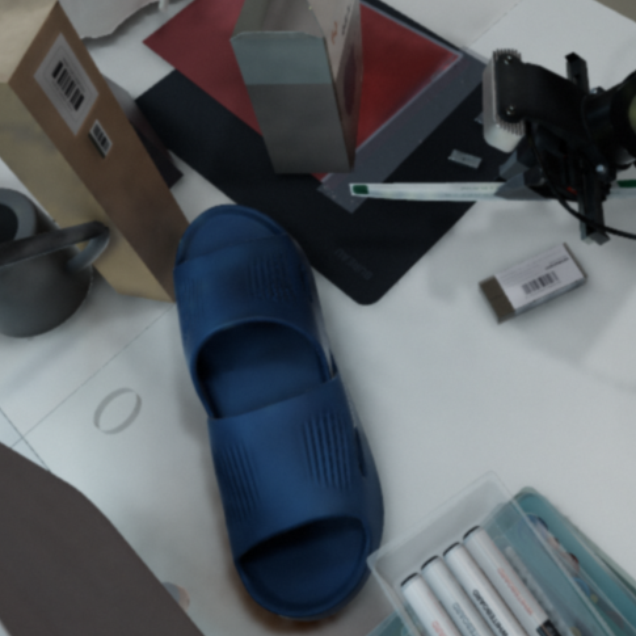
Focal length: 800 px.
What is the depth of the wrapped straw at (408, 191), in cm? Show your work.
True span: about 12.1 cm
Edges: (351, 191), (494, 191)
Apparent span = 494 - 351 = 143 px
Depth = focal length * true span / apparent span = 800 * 12.1 / 143 = 67.7 cm
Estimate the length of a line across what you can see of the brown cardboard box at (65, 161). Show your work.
True span: about 9.0 cm
Edges: (30, 192), (123, 111)
Apparent span = sqrt((123 - 30)^2 + (192 - 111)^2) = 123 px
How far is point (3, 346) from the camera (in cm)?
71.2
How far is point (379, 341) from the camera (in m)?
0.692
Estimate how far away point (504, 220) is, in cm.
74.8
